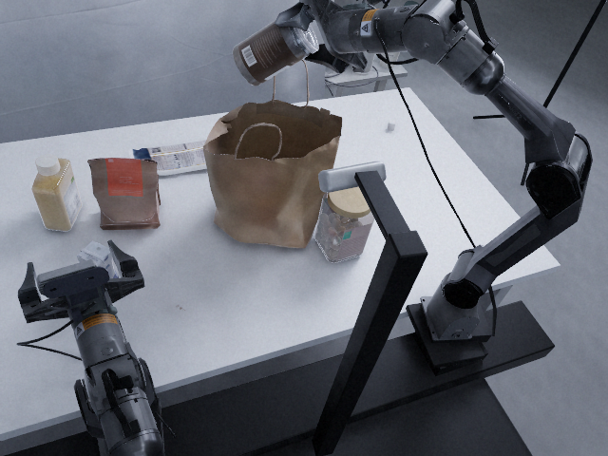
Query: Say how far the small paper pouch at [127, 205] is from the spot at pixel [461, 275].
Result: I'd say 646 millimetres.
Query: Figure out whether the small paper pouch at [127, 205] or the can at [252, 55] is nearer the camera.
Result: I'd say the can.
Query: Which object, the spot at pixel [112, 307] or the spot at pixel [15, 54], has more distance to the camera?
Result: It's the spot at pixel [15, 54].
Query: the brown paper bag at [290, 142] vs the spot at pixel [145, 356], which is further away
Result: the brown paper bag at [290, 142]
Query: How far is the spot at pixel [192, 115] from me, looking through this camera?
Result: 1789 millimetres, roughly.
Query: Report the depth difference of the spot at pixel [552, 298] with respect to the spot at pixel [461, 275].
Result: That's about 1193 millimetres.
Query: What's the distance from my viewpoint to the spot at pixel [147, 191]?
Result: The camera is 1039 millimetres from the spot at pixel [147, 191].
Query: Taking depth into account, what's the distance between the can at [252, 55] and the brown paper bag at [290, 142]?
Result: 323 millimetres
